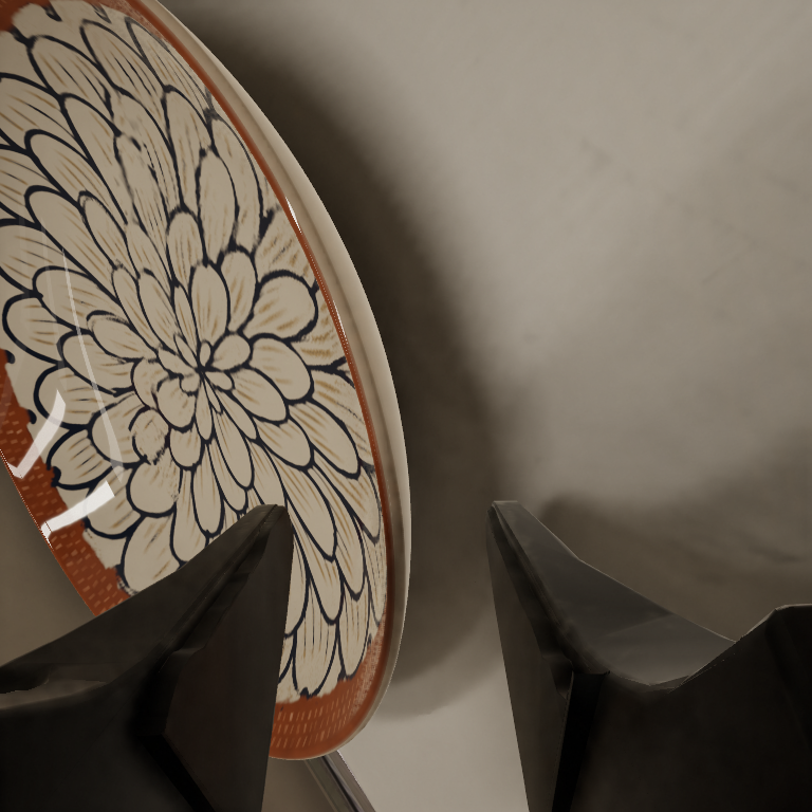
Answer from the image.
Estimate the distance between the fingertips and the spot at (512, 5). 0.08 m
How far should you strafe to line up with the spot at (221, 259)? 0.04 m left
Is the spot at (604, 282) inside 0.023 m of the manipulator's finger tips? True or false? false
What's the remaining forward stroke to the spot at (221, 259)? 0.08 m
